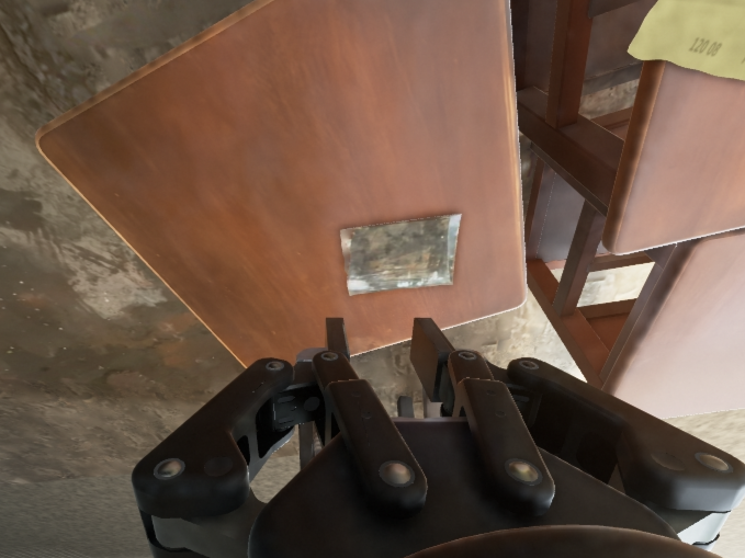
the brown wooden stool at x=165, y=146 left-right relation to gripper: left
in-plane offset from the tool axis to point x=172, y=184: left: 16.7 centimetres and up: 5.8 centimetres
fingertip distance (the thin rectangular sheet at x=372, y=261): 26.6 centimetres
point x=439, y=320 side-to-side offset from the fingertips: right: 13.9 centimetres
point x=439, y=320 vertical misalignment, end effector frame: down: 11.9 centimetres
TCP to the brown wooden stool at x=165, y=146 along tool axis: 21.7 centimetres
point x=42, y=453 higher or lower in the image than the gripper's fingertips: lower
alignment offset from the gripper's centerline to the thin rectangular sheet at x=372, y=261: right: 3.8 centimetres and down: 2.7 centimetres
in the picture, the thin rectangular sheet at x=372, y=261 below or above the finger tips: above
